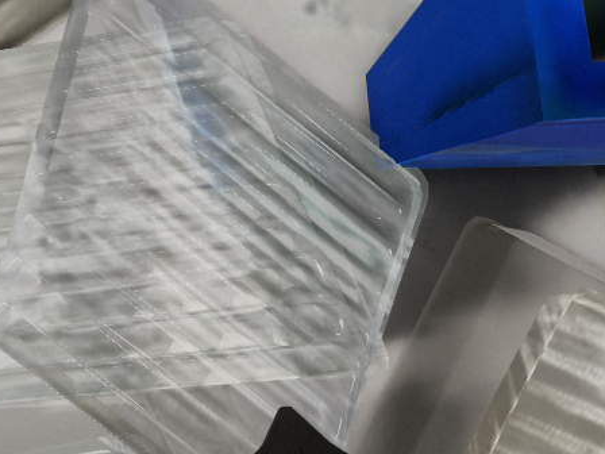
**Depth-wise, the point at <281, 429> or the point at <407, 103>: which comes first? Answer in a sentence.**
From the camera's viewpoint, the closer of the point at <281, 429> and the point at <407, 103> is the point at <281, 429>.

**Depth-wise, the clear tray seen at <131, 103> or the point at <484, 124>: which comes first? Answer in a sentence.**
From the camera's viewpoint, the closer of the clear tray seen at <131, 103> and the point at <484, 124> is the point at <484, 124>.

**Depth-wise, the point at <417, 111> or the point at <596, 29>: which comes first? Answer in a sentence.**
From the camera's viewpoint, the closer of the point at <417, 111> and the point at <596, 29> is the point at <596, 29>.

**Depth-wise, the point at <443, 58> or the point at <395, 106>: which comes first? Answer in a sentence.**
From the camera's viewpoint, the closer of the point at <443, 58> and the point at <395, 106> is the point at <443, 58>.

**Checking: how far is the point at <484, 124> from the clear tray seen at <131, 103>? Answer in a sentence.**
The estimated distance from the clear tray seen at <131, 103> to the point at <484, 124> is 0.112 m.

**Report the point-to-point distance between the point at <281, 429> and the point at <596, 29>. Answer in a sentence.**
From the point at <281, 429> to the point at <596, 29> it is 0.115 m.

